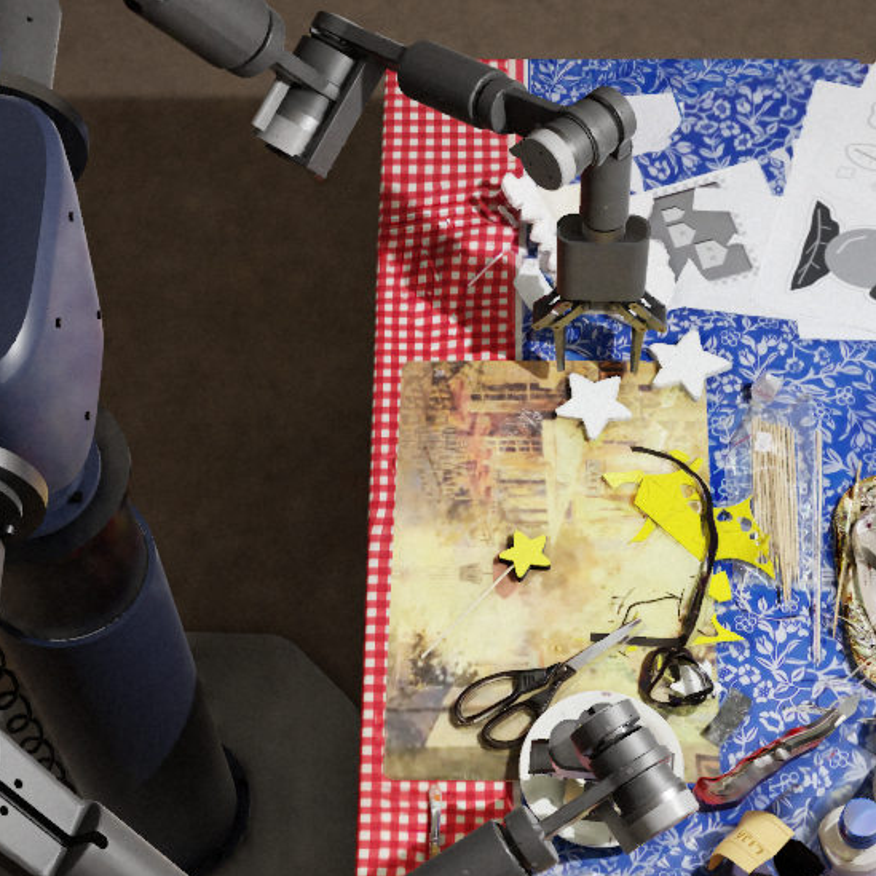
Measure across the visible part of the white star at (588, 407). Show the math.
True size ≈ 7.0 cm
Edge pixels: (561, 405), (629, 411)
Size in the image = sqrt((629 - 561)^2 + (411 - 405)^2) = 68 px
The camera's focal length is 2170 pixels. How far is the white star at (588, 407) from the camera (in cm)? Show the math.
Depth = focal length * true size / size in the image = 2170 * 7.0 / 68 = 223.4 cm
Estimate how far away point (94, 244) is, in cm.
327.1
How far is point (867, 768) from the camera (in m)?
2.068
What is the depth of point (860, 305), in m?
2.312
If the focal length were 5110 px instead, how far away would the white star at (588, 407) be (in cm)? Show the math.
Depth = focal length * true size / size in the image = 5110 * 7.0 / 68 = 526.0 cm
